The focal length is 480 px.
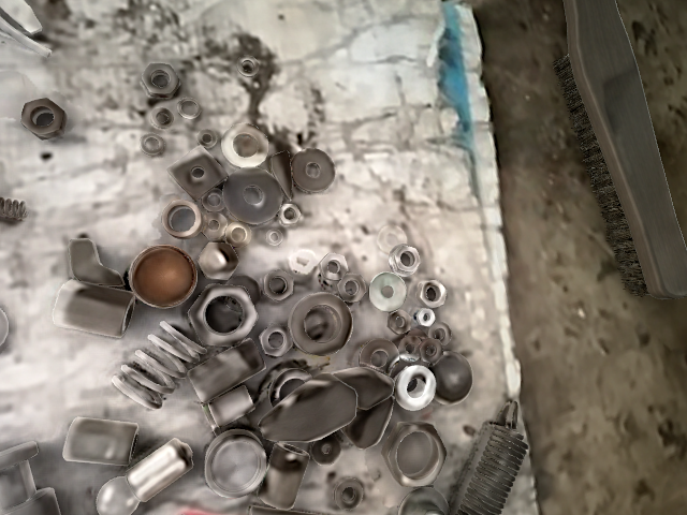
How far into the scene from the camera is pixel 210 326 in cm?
19.5

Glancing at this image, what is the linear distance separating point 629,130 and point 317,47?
0.16m

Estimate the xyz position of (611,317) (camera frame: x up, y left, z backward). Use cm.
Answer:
(-3.1, -14.0, -24.8)

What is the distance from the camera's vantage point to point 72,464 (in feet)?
0.58

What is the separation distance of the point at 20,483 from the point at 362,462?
0.408ft

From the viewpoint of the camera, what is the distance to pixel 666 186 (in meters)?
0.24

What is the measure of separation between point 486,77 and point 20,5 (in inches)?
8.34

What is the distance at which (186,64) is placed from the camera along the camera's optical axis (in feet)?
0.68

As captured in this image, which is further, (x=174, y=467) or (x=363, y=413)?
(x=363, y=413)

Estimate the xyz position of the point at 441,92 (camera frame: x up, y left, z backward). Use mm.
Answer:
(83, -49, -239)

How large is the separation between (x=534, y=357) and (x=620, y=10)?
213 mm

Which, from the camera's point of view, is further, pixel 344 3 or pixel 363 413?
pixel 344 3

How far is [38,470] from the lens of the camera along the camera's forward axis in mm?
173

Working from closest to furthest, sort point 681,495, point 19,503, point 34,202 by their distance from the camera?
1. point 19,503
2. point 34,202
3. point 681,495

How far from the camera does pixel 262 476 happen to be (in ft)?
0.59

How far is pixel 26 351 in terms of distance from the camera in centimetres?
17.7

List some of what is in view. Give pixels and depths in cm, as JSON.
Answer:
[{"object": "long thin light-grey strip", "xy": [26, 41], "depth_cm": 18.8}, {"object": "small steel bush", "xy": [172, 205], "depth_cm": 19.1}, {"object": "wooden brush", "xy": [657, 254], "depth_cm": 23.3}, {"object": "steel cap", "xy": [224, 466], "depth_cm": 18.1}]

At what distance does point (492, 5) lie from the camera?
0.26 metres
